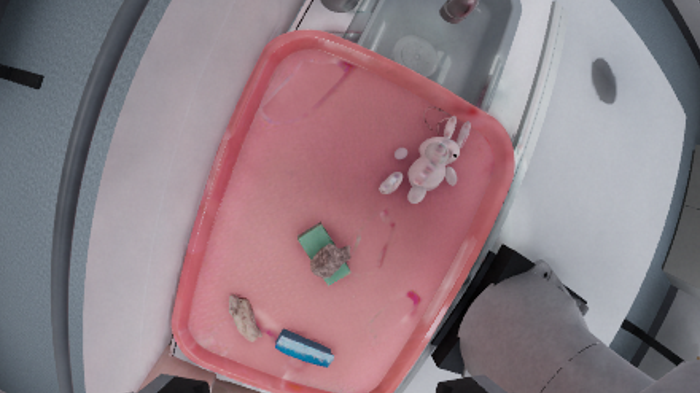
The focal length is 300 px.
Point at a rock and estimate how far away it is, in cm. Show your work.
Pixel: (336, 256)
Edges: (313, 275), (340, 248)
Apparent size = √((340 − 313)² + (275 − 248)²) = 38 px
Physical size ≈ 3.8 cm
Depth = focal length × physical size ÷ apparent size = 300 × 3.8 ÷ 38 = 30.0 cm
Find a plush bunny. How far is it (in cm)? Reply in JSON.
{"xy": [431, 177], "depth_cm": 27.7}
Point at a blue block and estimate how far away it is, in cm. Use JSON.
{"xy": [298, 344], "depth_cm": 33.1}
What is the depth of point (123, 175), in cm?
13.3
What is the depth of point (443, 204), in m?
0.316
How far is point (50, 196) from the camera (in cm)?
100.3
